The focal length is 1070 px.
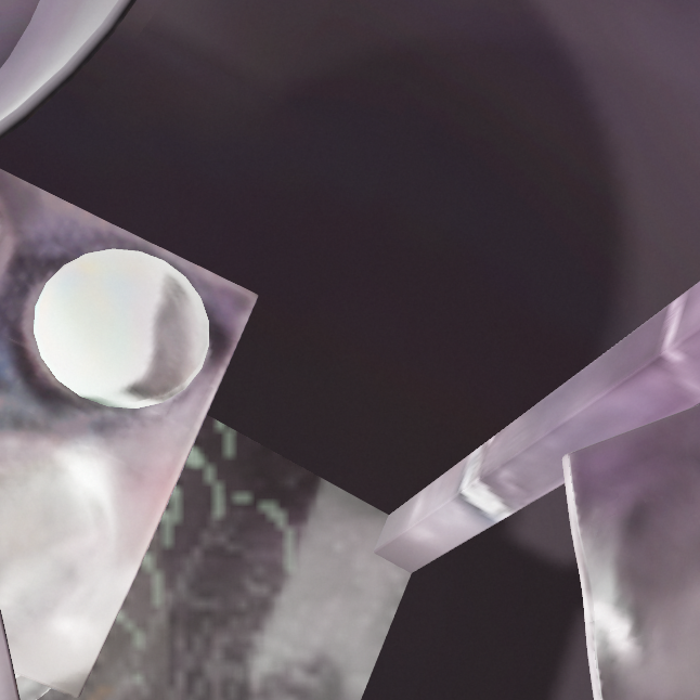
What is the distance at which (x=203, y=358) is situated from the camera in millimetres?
655

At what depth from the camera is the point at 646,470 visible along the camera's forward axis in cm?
41.3

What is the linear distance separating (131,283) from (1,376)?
9.6cm

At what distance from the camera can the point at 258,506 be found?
0.83 metres

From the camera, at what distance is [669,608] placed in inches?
15.11

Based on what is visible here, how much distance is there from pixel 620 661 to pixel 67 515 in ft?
1.11

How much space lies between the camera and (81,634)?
567 millimetres

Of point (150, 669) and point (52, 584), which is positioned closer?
point (52, 584)

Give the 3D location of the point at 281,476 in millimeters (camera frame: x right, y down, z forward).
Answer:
(-55, 100, 849)

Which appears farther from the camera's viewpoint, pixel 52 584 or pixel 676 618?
pixel 52 584

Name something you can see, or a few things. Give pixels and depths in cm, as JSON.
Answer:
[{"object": "white disc", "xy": [158, 346], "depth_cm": 63.9}]

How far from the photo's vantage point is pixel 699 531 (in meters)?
0.40

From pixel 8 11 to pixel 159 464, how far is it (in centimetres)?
26.0

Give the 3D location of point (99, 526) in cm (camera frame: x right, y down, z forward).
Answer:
(-14.2, 10.0, 60.0)

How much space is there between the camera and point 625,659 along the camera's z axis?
380 millimetres

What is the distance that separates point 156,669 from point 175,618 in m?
0.04

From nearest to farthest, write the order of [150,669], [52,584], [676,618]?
[676,618] → [52,584] → [150,669]

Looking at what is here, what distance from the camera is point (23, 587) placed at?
57.9 cm
